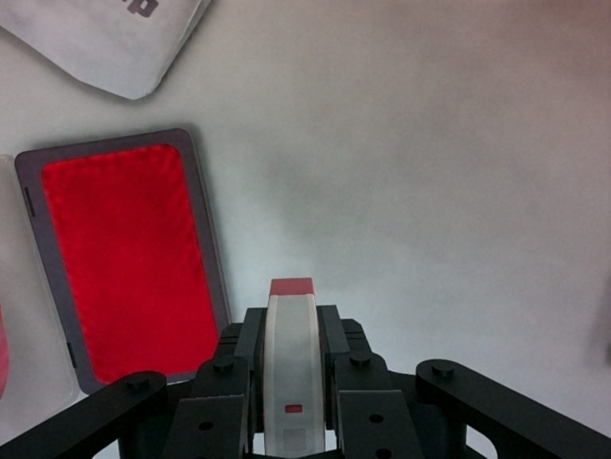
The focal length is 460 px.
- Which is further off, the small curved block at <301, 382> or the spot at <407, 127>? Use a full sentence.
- Of the small curved block at <301, 382> and the spot at <407, 127>, the camera is farther from the spot at <407, 127>.
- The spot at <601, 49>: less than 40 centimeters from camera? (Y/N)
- Y
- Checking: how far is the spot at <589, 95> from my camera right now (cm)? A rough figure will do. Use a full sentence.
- The distance between the lens and the spot at <589, 95> is 22 centimeters.
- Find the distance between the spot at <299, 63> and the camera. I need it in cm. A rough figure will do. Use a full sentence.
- The camera is separated from the spot at <299, 63> by 22 centimeters.
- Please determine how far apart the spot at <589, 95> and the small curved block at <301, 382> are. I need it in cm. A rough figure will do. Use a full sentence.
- The distance of the spot at <589, 95> from the small curved block at <301, 382> is about 20 centimeters.
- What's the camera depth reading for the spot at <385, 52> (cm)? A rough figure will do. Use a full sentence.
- The spot at <385, 52> sits 22 centimeters from the camera.
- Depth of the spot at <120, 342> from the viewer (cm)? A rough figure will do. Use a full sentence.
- Seen from the camera, the spot at <120, 342> lies at a depth of 23 centimeters.
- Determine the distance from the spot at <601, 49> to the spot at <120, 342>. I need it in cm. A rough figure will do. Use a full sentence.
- The spot at <601, 49> and the spot at <120, 342> sit about 27 centimeters from each other.
